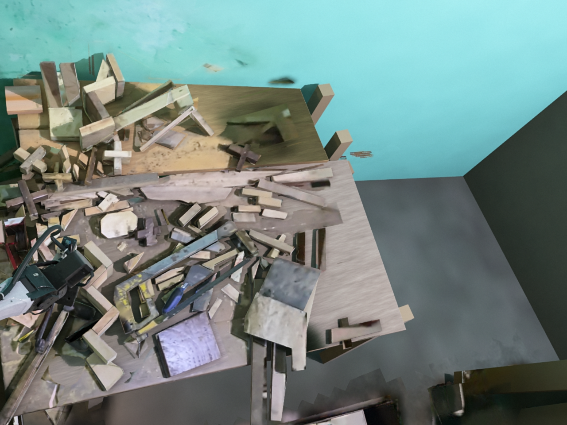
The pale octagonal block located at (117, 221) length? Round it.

0.1 m.

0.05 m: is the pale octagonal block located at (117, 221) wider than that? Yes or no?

Yes.

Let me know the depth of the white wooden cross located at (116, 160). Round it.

1.5 m.

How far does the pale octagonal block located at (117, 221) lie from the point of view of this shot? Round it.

1.5 m.

